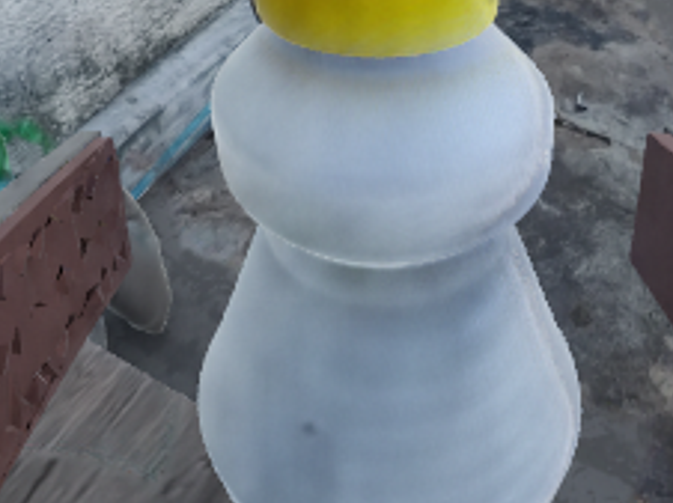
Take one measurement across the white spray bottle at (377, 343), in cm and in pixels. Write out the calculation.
Real span ≈ 6.5 cm
Opposite edges: (211, 343), (565, 343)
Span in the image = 565 - 211 = 354 px
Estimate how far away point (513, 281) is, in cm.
10.7
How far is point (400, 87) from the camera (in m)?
0.074
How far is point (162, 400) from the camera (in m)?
0.305
